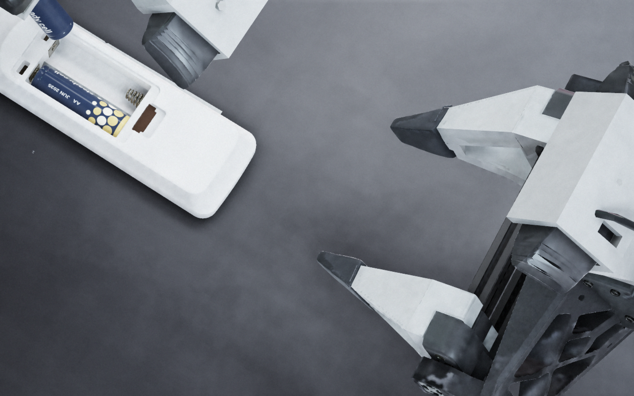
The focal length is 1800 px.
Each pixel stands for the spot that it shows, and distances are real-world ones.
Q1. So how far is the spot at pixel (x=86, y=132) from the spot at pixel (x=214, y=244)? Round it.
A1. In the real scene, the spot at pixel (x=86, y=132) and the spot at pixel (x=214, y=244) are separated by 8cm, point to point.

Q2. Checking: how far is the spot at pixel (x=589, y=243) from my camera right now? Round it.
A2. The distance from the camera to the spot at pixel (x=589, y=243) comes out to 63cm.

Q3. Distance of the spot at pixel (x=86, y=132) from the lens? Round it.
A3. The range from the camera to the spot at pixel (x=86, y=132) is 86cm.

